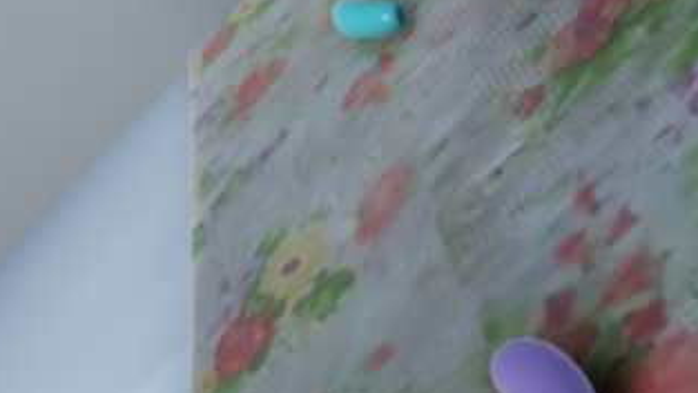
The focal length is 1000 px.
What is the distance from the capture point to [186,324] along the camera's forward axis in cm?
138.2

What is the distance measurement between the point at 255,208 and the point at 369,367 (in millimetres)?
188

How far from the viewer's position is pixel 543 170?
337mm

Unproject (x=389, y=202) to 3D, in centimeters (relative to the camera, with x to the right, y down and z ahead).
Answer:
(1.6, 0.2, 40.6)

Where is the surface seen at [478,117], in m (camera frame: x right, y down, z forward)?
(0.051, -0.031, 0.396)

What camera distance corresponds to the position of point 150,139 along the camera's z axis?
7.065 feet

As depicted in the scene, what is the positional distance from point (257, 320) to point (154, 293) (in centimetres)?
115.5

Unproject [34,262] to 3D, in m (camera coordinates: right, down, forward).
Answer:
(-0.662, 0.142, 2.200)

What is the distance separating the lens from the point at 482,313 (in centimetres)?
30.9

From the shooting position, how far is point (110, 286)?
172.4 centimetres

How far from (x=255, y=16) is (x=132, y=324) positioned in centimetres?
88.3

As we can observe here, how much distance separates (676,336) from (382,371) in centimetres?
11.5

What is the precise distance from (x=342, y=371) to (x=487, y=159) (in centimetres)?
9.5

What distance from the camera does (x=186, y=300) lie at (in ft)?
4.72

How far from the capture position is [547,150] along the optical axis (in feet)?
1.12

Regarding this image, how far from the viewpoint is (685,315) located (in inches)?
9.57

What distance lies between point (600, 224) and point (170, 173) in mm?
1649

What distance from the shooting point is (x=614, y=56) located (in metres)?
0.35
